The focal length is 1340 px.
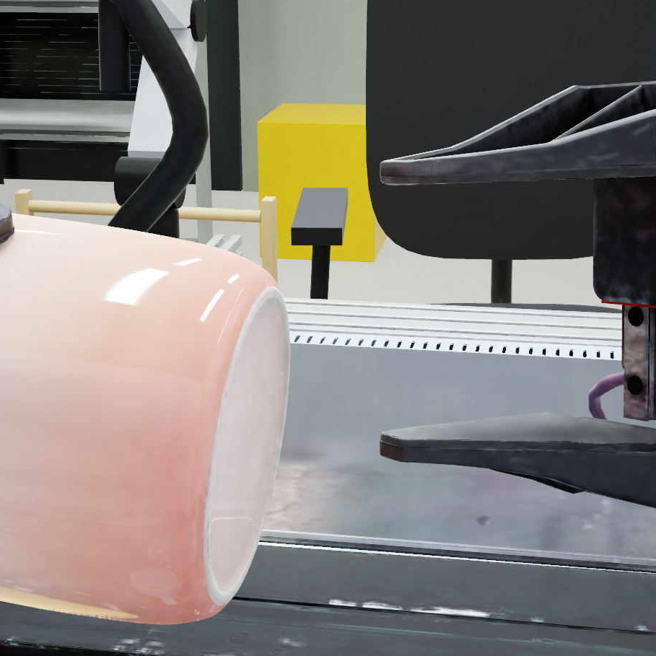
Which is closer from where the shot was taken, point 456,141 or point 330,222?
point 330,222

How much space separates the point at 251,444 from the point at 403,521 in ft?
1.704

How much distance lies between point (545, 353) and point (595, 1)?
1.143 meters

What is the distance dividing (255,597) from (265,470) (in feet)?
1.359

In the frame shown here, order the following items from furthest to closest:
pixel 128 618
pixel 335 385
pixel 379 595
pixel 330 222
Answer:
pixel 330 222 → pixel 335 385 → pixel 379 595 → pixel 128 618

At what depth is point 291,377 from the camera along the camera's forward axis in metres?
1.052

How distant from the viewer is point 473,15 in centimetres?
210.2

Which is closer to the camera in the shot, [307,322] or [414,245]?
[307,322]

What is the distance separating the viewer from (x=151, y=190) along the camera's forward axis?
1.238 meters

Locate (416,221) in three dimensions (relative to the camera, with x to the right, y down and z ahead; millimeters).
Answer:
(142, -172, 2157)

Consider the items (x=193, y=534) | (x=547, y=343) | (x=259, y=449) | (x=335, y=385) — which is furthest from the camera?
(x=547, y=343)

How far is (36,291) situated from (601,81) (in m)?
1.939

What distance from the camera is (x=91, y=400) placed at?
0.262 m

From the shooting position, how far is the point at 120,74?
1.209 m

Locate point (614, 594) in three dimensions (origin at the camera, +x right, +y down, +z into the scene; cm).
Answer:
(15.5, 14.4, 72.4)

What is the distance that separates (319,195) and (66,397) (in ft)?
5.789

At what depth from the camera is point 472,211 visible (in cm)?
215.0

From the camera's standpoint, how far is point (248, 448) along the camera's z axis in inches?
12.05

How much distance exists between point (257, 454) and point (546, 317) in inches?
35.57

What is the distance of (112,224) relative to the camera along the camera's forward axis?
1259mm

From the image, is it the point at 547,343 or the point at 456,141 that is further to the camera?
the point at 456,141

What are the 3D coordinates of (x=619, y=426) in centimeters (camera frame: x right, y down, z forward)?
(7.8, 2.6, 35.7)

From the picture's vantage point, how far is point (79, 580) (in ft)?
0.896
